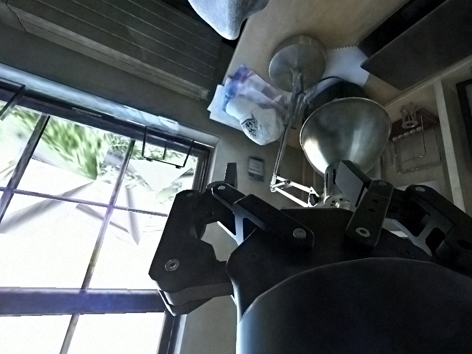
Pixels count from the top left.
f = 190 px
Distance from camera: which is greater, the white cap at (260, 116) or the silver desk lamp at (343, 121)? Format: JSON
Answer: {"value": "white cap"}
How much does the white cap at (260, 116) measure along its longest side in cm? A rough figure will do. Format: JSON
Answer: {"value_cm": 23}
